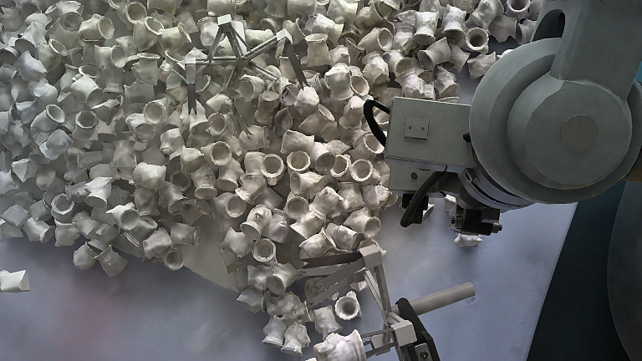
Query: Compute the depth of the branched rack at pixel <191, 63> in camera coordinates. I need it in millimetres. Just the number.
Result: 686
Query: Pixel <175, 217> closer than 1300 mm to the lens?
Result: yes
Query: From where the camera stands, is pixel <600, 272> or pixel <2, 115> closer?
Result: pixel <2, 115>
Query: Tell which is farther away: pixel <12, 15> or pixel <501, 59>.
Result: pixel <12, 15>
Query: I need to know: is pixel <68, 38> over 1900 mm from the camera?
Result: no
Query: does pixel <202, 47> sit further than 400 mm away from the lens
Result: yes
